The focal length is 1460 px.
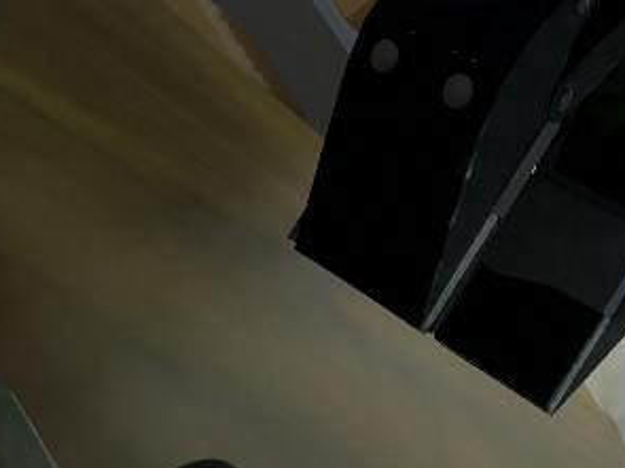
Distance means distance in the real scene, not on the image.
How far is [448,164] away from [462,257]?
0.61 inches

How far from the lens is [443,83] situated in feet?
0.678

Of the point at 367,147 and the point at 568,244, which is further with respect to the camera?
the point at 568,244

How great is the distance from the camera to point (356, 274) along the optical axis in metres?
0.221

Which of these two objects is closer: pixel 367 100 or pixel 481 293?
pixel 367 100

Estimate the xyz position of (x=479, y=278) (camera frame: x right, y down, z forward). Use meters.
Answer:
(0.032, 0.008, 0.279)

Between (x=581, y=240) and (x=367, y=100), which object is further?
(x=581, y=240)

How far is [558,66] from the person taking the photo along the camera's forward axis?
0.693 ft

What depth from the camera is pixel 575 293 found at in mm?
270

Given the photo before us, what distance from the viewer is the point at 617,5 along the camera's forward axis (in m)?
0.221

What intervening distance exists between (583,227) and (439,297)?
6.7cm

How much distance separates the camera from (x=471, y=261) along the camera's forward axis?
8.59 inches

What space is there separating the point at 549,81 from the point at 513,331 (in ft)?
0.241

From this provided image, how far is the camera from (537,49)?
0.204 m

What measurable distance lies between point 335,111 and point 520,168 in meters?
0.029

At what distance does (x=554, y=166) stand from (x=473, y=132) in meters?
0.079

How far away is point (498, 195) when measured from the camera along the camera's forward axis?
8.45 inches

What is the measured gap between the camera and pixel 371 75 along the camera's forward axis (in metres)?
0.214

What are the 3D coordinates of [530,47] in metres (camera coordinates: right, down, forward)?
(0.030, -0.026, 0.203)

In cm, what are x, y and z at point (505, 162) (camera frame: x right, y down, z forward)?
(2.8, -1.0, 21.2)

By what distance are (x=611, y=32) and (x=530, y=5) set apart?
15 mm
